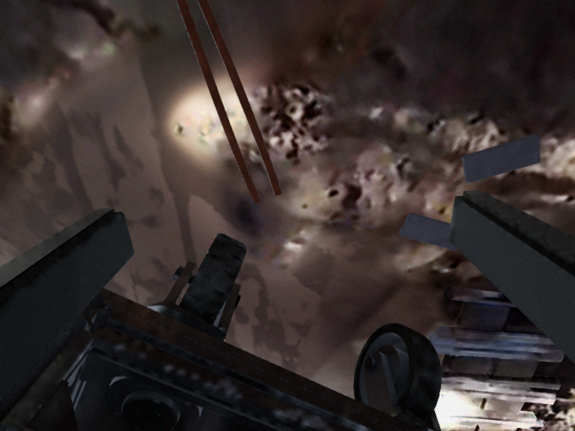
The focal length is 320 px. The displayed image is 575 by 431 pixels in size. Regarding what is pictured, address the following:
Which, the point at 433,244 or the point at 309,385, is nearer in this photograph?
the point at 309,385

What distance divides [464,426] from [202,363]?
68.8 centimetres

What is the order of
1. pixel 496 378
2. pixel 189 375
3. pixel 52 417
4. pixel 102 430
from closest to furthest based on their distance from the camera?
pixel 52 417 < pixel 189 375 < pixel 102 430 < pixel 496 378

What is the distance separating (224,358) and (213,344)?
0.014 metres

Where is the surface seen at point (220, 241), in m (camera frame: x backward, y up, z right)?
(-0.407, -0.033, -0.086)

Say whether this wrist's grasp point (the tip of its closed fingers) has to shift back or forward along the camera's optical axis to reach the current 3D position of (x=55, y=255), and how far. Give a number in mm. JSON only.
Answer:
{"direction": "back", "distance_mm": 22}

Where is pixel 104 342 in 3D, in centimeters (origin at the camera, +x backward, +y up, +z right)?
(-22.1, -8.8, -12.7)

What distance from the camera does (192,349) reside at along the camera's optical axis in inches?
9.82

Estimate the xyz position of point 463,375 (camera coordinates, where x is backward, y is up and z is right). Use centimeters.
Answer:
(-59.9, -30.1, 33.2)

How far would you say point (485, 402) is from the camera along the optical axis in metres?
0.630

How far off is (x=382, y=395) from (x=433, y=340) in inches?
7.22

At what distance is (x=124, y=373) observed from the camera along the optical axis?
235mm

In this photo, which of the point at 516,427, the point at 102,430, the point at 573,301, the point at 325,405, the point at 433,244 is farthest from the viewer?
the point at 516,427

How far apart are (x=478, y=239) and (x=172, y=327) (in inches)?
9.63

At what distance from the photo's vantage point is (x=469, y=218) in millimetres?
72

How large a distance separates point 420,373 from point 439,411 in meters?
0.322

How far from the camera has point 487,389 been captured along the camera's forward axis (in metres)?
0.608

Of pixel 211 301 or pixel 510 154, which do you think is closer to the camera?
pixel 211 301

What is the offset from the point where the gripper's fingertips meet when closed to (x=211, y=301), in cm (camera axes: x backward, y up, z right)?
(-28.4, -9.6, -8.7)

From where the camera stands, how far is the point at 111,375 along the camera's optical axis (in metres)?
0.240

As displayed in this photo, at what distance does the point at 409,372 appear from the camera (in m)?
0.435

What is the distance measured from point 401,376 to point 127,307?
1.266 feet

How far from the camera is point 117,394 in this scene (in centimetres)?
28.3

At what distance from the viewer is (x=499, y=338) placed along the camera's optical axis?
0.548 metres

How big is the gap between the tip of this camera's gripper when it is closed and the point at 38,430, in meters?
0.195

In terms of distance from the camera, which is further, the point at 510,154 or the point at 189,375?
the point at 510,154

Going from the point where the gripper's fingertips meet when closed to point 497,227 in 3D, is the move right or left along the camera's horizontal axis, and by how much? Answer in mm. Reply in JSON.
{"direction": "right", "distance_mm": 41}
